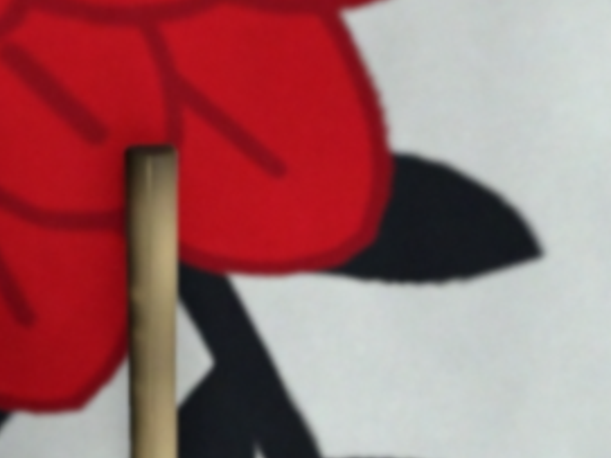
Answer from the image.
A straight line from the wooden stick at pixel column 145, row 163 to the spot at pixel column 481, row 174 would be 5 centimeters long.
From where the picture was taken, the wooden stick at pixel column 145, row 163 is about 15 centimeters away.
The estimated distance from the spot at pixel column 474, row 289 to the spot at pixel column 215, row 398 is 4 centimeters.
